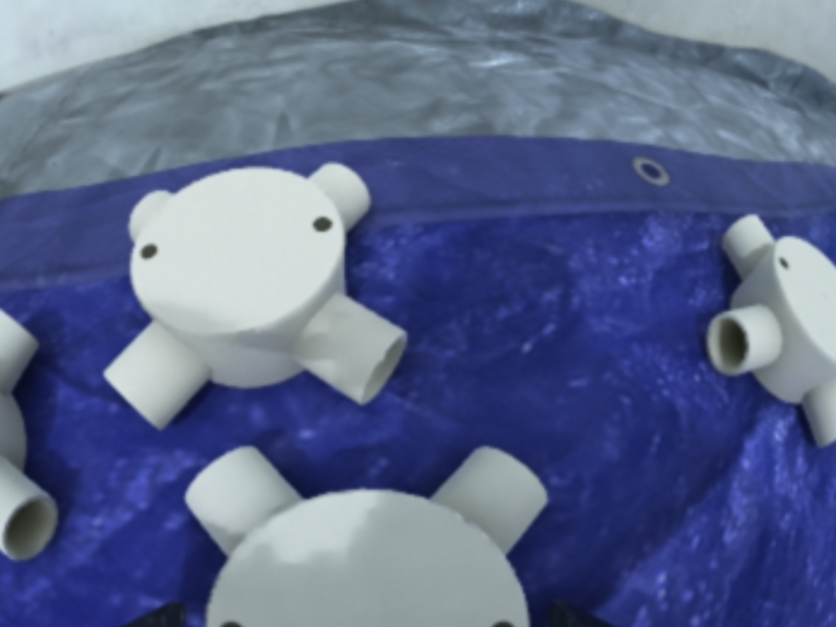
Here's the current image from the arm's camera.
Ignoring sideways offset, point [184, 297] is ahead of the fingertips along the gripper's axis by 2 cm.
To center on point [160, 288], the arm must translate left.
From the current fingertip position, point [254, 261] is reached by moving 3 cm to the left, 9 cm up and 3 cm forward.
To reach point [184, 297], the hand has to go left.
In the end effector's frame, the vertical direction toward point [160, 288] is up.
